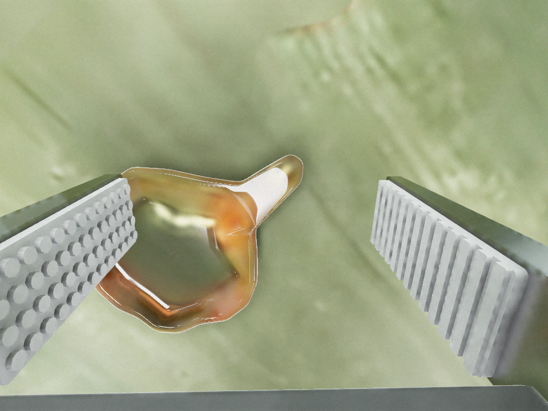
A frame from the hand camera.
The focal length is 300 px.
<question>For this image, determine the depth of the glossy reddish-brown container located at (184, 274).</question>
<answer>Measured from the camera, the glossy reddish-brown container located at (184, 274) is 13.9 cm away.</answer>
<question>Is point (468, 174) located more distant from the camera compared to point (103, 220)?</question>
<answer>yes</answer>
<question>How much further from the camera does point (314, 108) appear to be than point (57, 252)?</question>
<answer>Relative to point (57, 252), point (314, 108) is further back by 7.8 cm.</answer>
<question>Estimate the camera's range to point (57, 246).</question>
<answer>The depth at point (57, 246) is 6.1 cm.</answer>
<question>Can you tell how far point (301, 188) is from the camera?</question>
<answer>The distance from the camera to point (301, 188) is 14.7 cm.</answer>
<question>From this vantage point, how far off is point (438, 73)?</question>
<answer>The estimated depth of point (438, 73) from the camera is 14.0 cm.</answer>
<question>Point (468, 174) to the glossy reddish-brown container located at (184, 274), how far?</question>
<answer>The straight-line distance between point (468, 174) and the glossy reddish-brown container located at (184, 274) is 15.2 cm.</answer>
